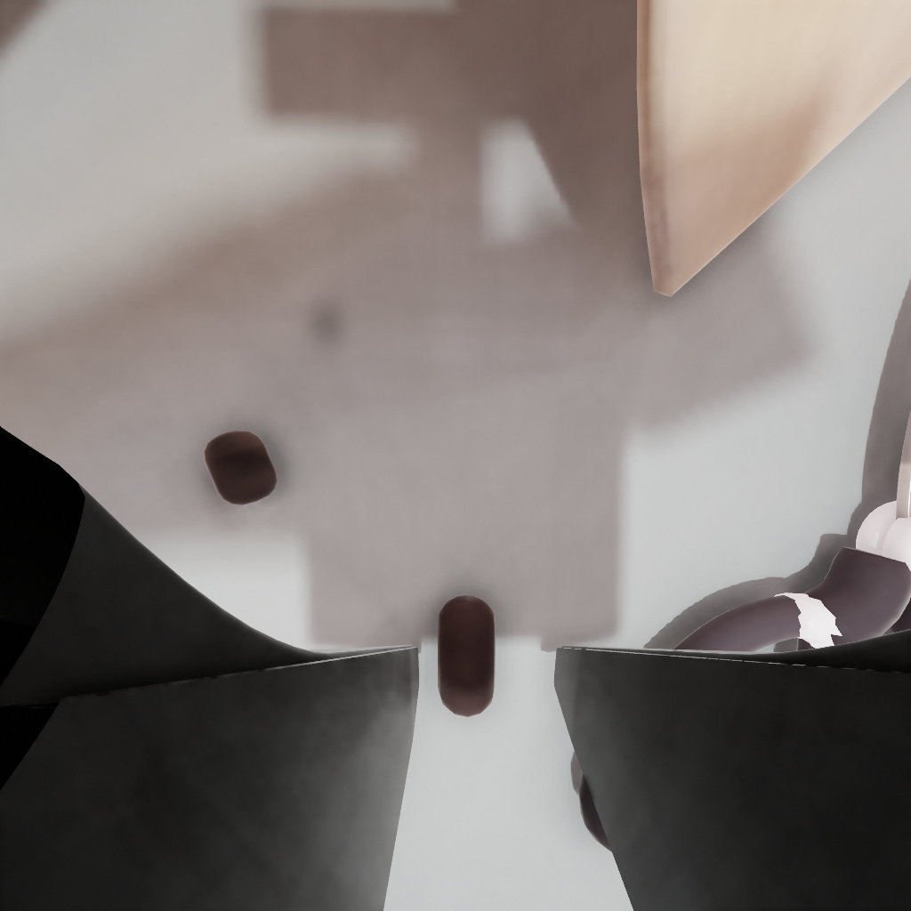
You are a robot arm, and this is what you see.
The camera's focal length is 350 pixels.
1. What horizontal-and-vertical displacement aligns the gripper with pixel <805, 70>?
right: 6 cm; up: 12 cm
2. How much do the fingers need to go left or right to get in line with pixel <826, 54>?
right: 6 cm
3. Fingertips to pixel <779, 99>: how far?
roughly 13 cm
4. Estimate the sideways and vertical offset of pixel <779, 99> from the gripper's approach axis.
right: 5 cm; up: 12 cm
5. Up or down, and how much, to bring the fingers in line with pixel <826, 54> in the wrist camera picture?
up: 13 cm
